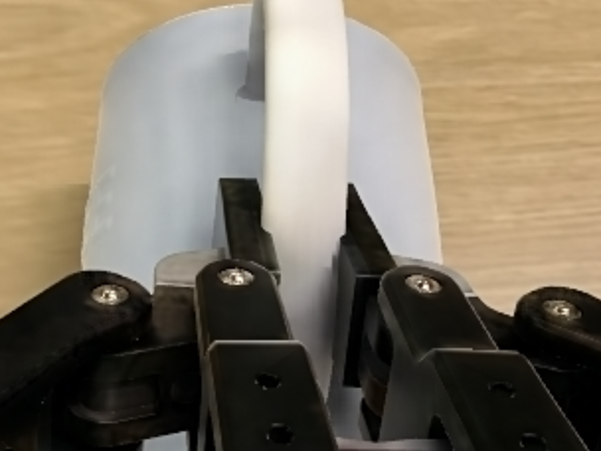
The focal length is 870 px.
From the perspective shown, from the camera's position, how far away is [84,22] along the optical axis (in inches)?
11.81

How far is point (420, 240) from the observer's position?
0.20 meters

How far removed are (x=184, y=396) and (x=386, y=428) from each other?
28 mm

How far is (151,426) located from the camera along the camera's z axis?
4.86 inches

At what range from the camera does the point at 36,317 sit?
0.361 feet

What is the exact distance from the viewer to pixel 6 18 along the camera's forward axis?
29.5 cm

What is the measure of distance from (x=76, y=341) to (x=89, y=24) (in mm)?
216

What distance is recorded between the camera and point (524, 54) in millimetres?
329

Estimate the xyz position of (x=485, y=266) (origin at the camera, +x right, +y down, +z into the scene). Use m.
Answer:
(0.058, 0.012, 0.290)

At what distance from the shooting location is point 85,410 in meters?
0.12

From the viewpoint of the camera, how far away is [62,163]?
0.907 feet

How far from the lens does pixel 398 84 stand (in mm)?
216

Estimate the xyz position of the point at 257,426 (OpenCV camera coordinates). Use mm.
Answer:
(-5, 20, 91)

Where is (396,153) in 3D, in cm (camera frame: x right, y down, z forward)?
(2.1, -1.7, 20.2)
